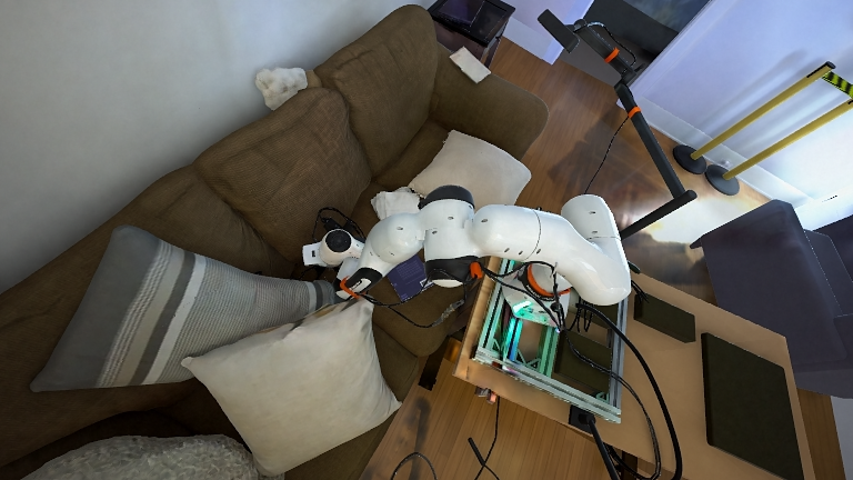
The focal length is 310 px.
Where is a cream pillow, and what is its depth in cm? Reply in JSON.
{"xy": [287, 392], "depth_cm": 75.4}
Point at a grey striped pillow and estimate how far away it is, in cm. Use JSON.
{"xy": [129, 297], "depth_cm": 63.3}
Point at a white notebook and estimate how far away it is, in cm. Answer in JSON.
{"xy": [475, 75], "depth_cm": 147.9}
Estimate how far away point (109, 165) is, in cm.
77.1
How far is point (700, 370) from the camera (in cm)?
103.7
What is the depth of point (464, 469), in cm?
140.2
